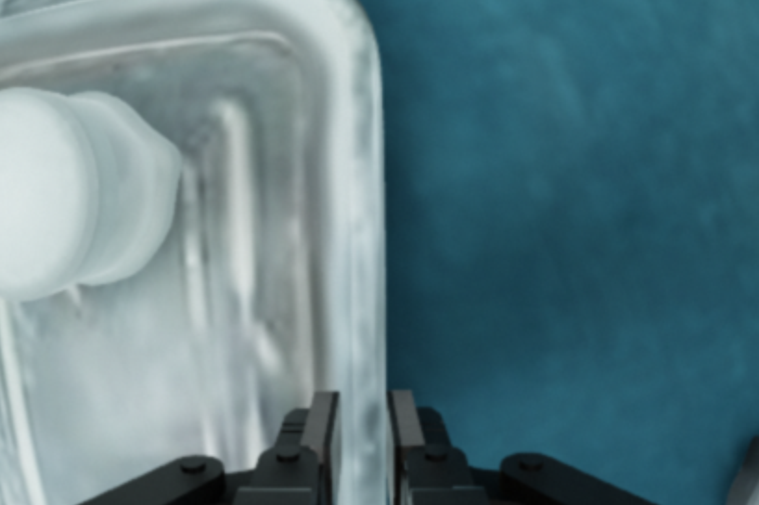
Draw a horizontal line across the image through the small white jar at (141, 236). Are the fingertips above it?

no

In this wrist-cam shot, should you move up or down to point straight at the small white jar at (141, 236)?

up

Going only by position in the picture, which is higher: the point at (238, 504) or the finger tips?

the finger tips

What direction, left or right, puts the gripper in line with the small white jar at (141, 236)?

left

